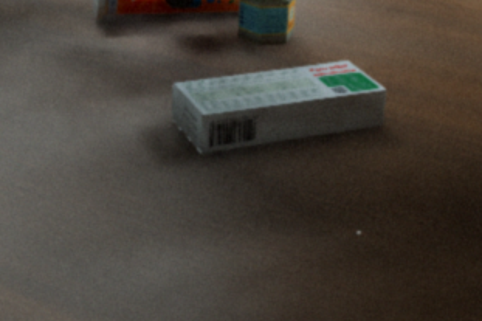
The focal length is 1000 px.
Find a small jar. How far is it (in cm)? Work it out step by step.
Pixel: (268, 27)
Edge pixels: (238, 14), (294, 18)
Apparent size = √((294 - 238)² + (18 - 14)²) = 56 px
Physical size ≈ 4.1 cm
Depth = focal length · physical size / apparent size = 1000 · 4.1 / 56 = 73.2 cm
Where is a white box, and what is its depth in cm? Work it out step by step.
Pixel: (361, 98)
Edge pixels: (172, 120), (385, 91)
Apparent size = √((385 - 172)² + (120 - 91)²) = 215 px
Physical size ≈ 13.1 cm
Depth = focal length · physical size / apparent size = 1000 · 13.1 / 215 = 60.9 cm
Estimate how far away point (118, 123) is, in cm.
60.5
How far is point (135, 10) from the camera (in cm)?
77.6
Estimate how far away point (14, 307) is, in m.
0.43
